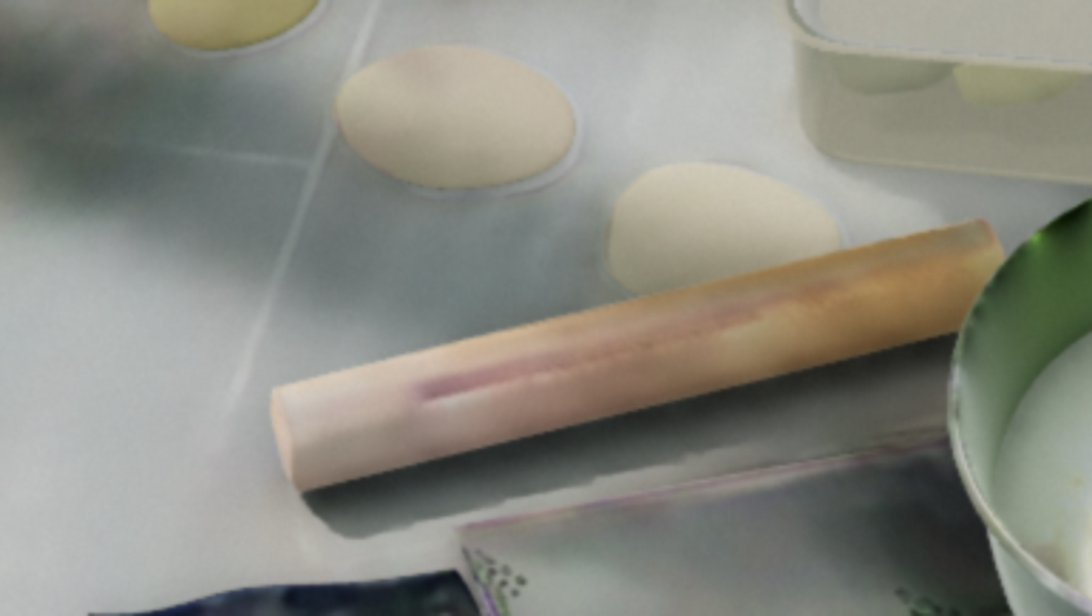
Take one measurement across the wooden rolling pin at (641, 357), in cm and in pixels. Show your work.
Physical span ≈ 3.0 cm
Endpoints: (628, 301), (653, 405)
Apparent span = √((653 - 628)² + (405 - 301)²) = 107 px
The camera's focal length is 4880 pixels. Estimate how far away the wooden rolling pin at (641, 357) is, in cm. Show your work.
Distance = focal length · physical span / apparent span = 4880 · 3.0 / 107 = 136.8 cm
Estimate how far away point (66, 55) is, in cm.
152.0
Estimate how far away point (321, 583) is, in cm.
132.2
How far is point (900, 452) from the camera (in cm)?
135.7
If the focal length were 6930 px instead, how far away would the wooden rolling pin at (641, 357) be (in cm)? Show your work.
Distance = focal length · physical span / apparent span = 6930 · 3.0 / 107 = 194.3 cm
